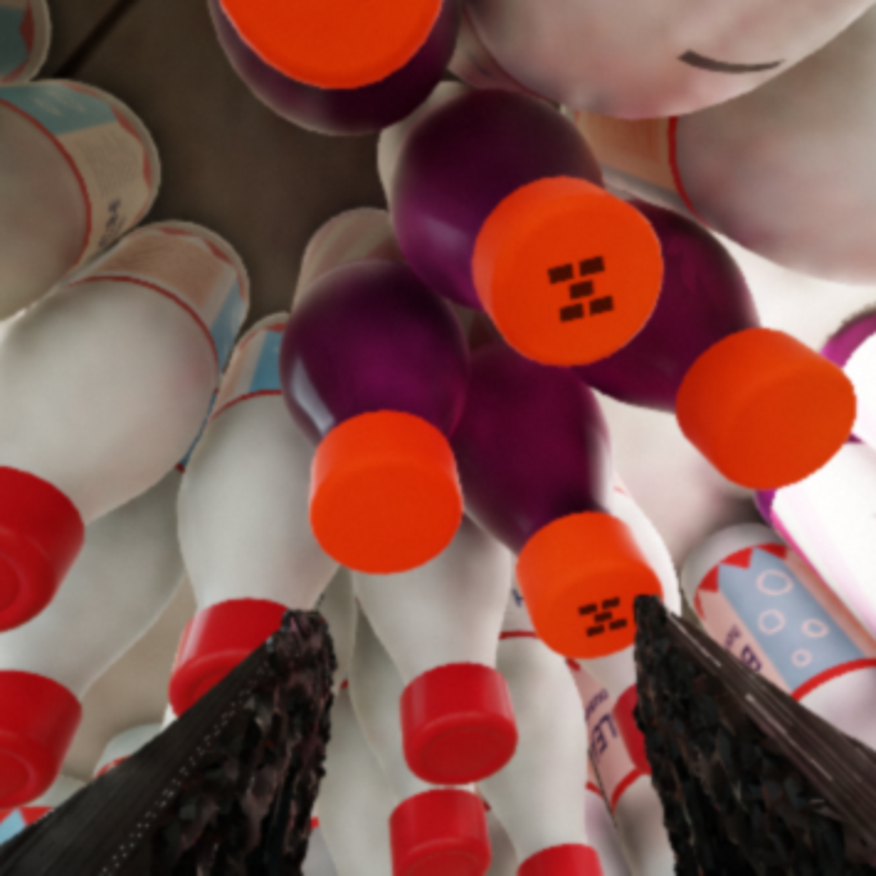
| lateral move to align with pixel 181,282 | left by 88 millimeters |
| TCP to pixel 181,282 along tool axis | 113 millimeters |
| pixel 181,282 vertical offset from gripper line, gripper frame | up by 30 millimeters |
